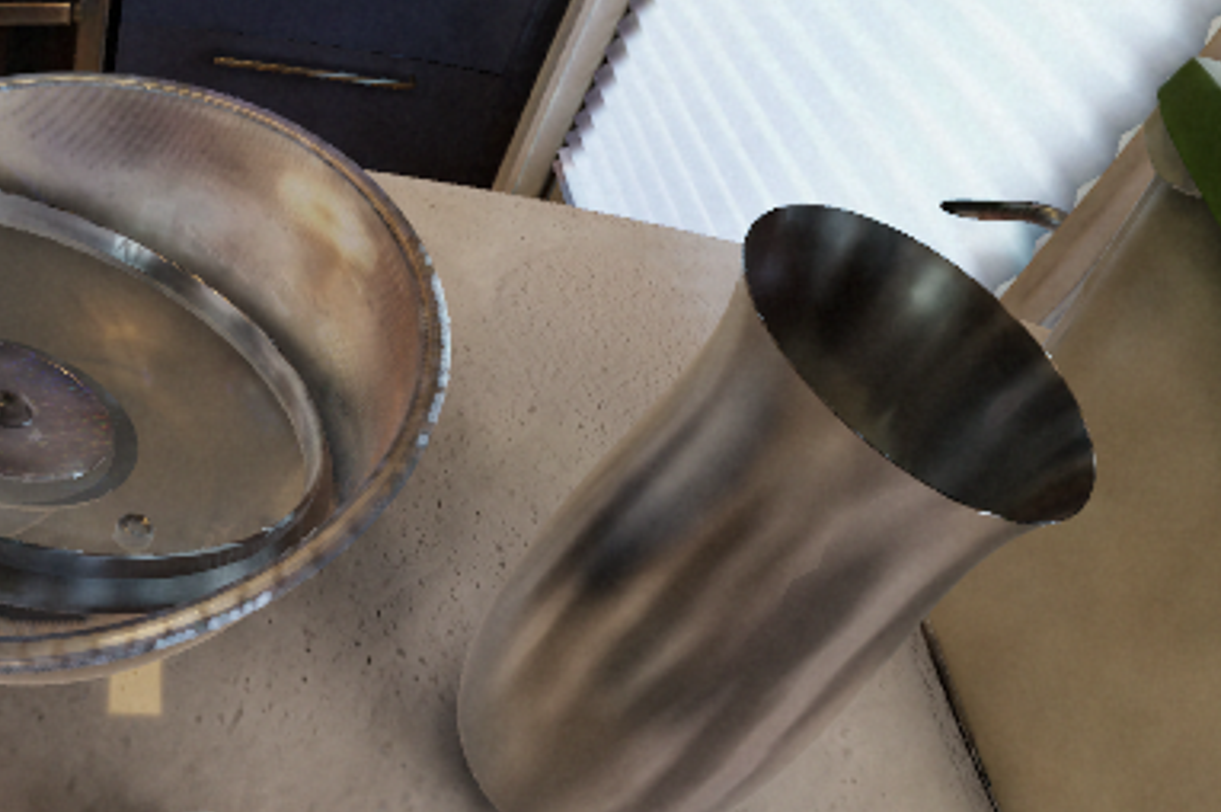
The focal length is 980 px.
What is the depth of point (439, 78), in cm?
149.7
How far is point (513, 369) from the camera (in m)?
0.35
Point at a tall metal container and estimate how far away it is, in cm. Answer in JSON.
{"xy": [934, 420], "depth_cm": 20.2}
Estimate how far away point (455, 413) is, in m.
0.33
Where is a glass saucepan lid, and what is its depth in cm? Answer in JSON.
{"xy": [27, 439], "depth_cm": 21.3}
